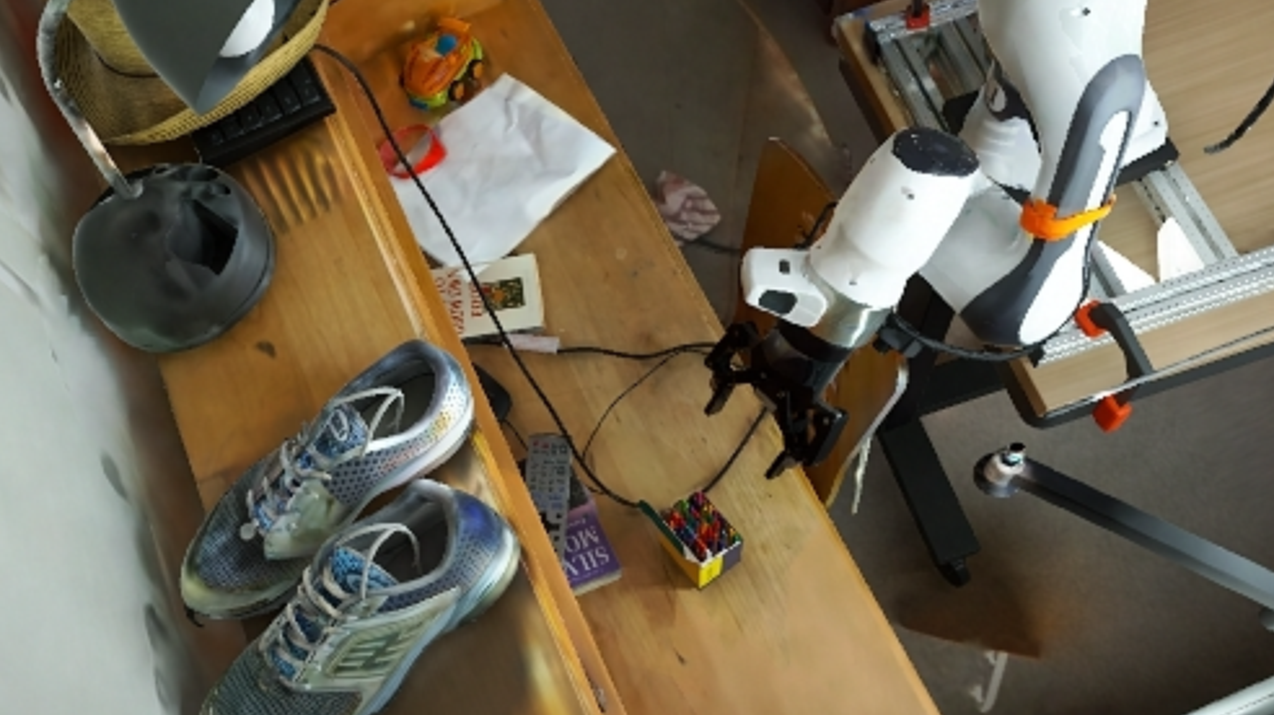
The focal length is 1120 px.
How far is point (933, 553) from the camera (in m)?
1.832
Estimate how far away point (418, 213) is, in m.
1.489
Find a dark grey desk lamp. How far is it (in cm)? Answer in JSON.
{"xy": [208, 14], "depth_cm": 61.1}
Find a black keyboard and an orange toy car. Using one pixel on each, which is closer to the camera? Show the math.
Black keyboard: pixel (218, 148), depth ≈ 102.1 cm
Orange toy car: pixel (449, 53), depth ≈ 151.6 cm
Compare the depths: 102.1 < 151.6
Closer: black keyboard
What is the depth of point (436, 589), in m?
0.784
